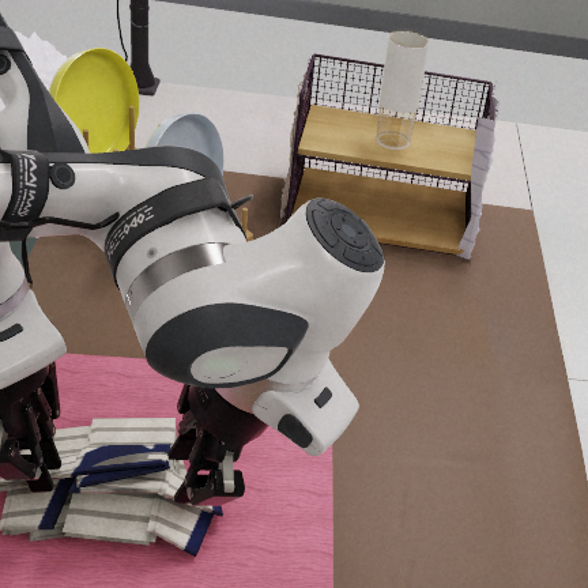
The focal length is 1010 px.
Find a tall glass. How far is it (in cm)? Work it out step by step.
Pixel: (406, 68)
Edges: (393, 149), (410, 30)
Size in pixels = √((410 − 393)² + (149 − 30)²) = 120 px
Real size ≈ 18.8 cm
Depth = focal length × real size / size in pixels = 1010 × 18.8 / 120 = 158.2 cm
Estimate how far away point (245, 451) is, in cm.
111.6
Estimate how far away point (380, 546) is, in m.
1.159
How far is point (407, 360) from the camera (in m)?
1.430
